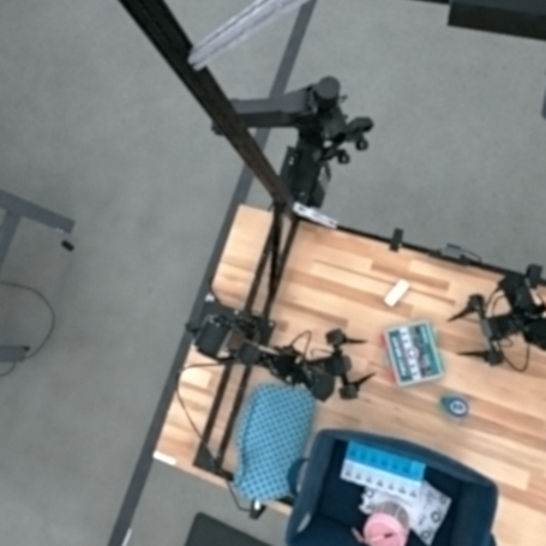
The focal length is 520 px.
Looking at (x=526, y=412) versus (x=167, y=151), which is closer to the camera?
(x=526, y=412)

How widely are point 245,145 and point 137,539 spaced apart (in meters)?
2.02

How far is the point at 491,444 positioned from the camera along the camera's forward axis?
132.3 centimetres

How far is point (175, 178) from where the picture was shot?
2.55 metres

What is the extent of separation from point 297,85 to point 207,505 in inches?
76.64

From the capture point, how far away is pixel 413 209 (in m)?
2.28

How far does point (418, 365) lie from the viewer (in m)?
1.34

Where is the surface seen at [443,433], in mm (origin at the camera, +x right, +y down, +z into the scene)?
(435, 409, 1350)

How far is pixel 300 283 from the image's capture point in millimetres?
1487

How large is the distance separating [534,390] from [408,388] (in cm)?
30.6

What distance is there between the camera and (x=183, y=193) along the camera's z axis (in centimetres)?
252.7

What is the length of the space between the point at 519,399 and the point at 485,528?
1.208ft

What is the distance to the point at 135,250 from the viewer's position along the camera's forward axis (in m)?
2.54

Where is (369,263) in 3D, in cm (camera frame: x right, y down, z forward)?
(26.7, -2.8, 145.5)

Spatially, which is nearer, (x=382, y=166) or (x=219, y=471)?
(x=219, y=471)

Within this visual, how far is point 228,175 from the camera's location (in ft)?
8.17

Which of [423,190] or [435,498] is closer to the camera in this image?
[435,498]
